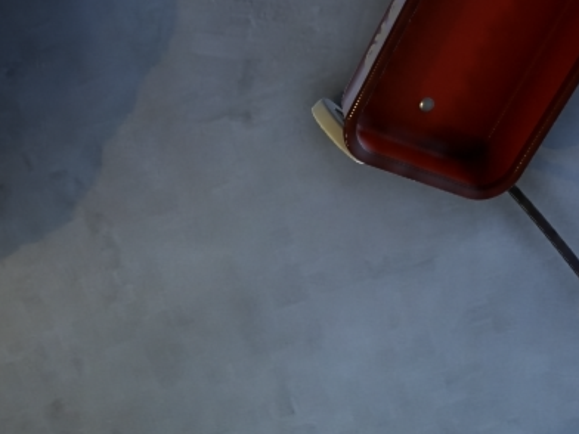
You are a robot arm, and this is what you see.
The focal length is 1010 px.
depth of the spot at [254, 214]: 295 millimeters.
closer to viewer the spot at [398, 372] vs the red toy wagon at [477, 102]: The red toy wagon at [477, 102].
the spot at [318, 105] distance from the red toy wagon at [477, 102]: 42 millimeters.
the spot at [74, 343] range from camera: 311 millimeters.
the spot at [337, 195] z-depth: 291 millimeters.
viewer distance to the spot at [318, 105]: 270 millimeters.
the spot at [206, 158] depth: 292 millimeters.
